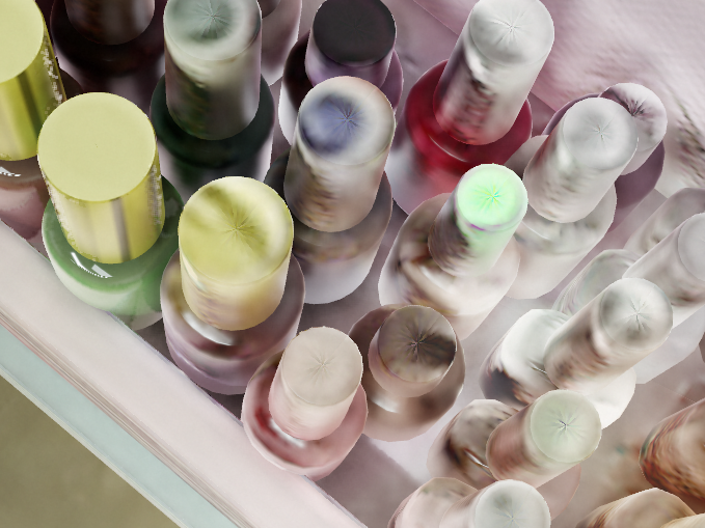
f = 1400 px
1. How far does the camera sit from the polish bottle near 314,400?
Close to 9.2 inches.
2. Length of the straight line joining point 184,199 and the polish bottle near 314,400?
I get 3.4 inches.
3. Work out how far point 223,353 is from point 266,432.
Close to 0.7 inches.
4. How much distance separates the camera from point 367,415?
Point 367,415 sits about 11.0 inches away.
